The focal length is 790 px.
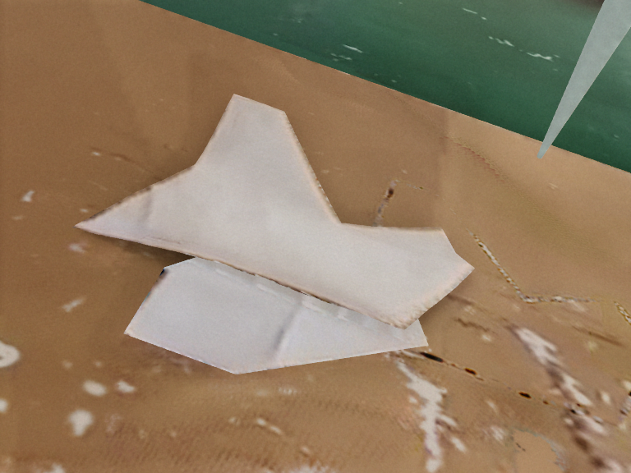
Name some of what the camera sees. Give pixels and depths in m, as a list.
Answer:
- white paper tissue (249, 221): 0.236 m

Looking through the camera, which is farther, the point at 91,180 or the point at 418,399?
the point at 91,180

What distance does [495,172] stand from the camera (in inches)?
12.76

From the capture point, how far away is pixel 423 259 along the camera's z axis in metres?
0.25

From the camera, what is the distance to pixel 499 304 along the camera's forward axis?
0.25 m

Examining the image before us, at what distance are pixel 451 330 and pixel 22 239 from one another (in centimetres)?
12.2

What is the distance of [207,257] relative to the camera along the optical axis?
0.22 metres

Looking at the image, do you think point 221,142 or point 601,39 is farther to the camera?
point 221,142

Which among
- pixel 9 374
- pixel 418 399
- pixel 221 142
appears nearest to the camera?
pixel 9 374

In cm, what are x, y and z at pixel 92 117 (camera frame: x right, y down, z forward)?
(-7.6, -4.1, 27.0)

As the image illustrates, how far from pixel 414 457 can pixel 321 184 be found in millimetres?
116

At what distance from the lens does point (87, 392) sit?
0.18m

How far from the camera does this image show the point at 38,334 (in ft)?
0.61

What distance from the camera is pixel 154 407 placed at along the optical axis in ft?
0.58

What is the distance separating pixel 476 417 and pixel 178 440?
0.257 ft

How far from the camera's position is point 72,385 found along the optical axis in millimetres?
176

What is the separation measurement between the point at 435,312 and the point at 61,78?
158 millimetres

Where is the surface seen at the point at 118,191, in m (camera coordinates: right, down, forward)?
(-0.060, -0.014, 0.240)
